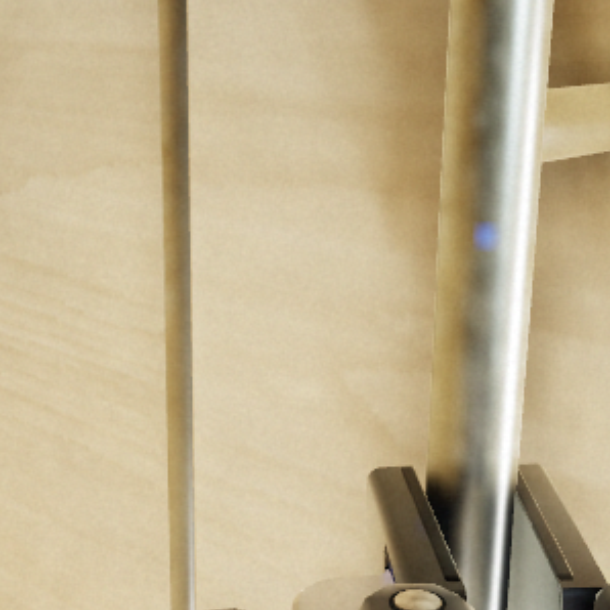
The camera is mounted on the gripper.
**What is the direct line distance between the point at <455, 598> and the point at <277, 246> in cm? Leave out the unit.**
10.7

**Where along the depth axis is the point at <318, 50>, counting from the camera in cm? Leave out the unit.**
20.5

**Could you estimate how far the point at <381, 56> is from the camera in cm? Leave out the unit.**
19.6

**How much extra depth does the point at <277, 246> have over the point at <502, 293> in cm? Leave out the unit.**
7.4

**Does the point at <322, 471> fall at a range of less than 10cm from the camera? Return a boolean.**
false

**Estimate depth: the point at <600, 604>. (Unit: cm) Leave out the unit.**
12.4

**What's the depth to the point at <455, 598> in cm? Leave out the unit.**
12.4

